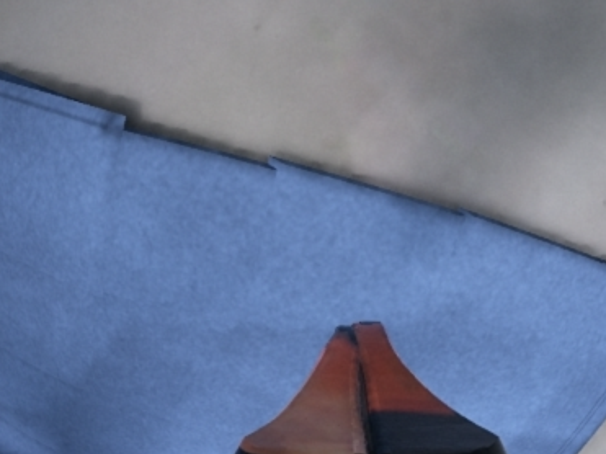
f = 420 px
point <66, 188> depth estimate	0.155m
point <139, 157> depth estimate	0.151m
point <43, 449> depth estimate	0.227m
point <53, 280> depth estimate	0.174m
point <397, 342> depth estimate	0.166m
point <520, 435> depth estimate	0.180m
point <592, 391> camera depth	0.168m
point <53, 280> / point <139, 157> distance	0.080m
